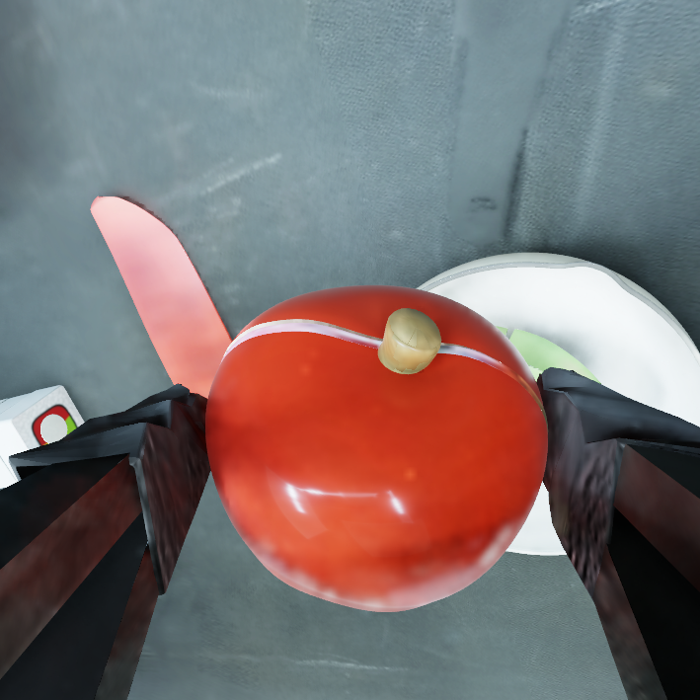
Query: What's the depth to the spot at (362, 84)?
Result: 20.6cm
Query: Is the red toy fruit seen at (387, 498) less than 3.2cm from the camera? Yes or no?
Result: No
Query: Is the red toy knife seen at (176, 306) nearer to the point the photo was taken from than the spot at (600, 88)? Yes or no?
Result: No
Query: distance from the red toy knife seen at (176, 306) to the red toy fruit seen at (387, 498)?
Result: 21.9cm
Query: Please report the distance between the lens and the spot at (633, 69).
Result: 17.9cm
